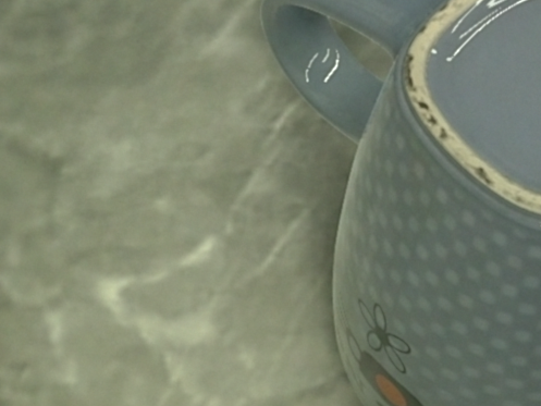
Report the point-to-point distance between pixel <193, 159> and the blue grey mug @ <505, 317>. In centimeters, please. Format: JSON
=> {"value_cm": 10}
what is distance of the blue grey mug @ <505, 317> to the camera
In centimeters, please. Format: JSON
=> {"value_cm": 32}
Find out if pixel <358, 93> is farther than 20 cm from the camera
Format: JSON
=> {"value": true}
